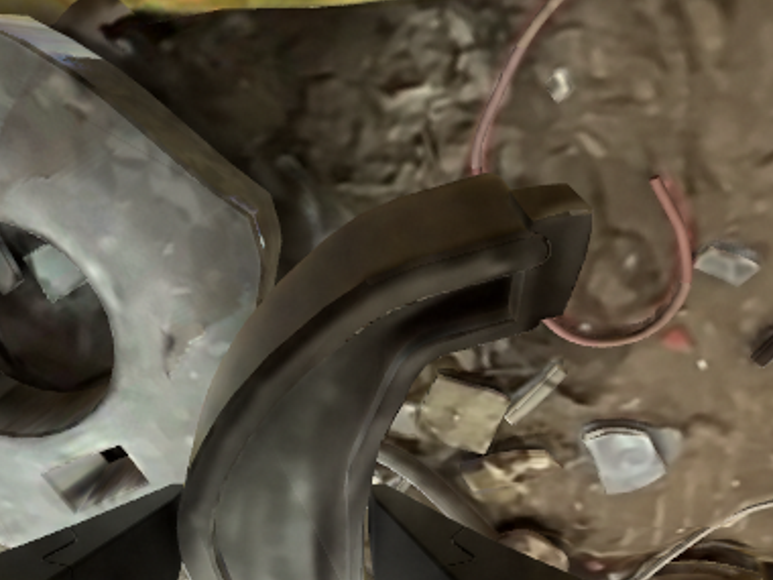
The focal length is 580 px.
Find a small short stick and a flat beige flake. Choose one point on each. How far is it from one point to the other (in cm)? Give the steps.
Small short stick: at (552, 381), depth ≈ 20.2 cm
Flat beige flake: at (446, 414), depth ≈ 21.7 cm
Difference in the image plane ≈ 3.7 cm
Depth difference = 21.7 − 20.2 = 1.5 cm
Straight-line distance = √(difference in the image plane² + depth difference²) = √(3.7² + 1.5²) = 4.0 cm
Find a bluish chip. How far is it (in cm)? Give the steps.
Position in the image: (625, 456)
Edge pixels: (596, 467), (652, 444)
Apparent size = √((652 − 596)² + (467 − 444)²) = 61 px
Actual size ≈ 2.1 cm
Depth = focal length × actual size / apparent size = 580 × 2.1 / 61 = 20.0 cm
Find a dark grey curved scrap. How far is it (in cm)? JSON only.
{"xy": [477, 233], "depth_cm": 9.1}
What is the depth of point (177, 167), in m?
0.152
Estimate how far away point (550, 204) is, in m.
0.089
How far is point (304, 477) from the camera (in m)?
0.116
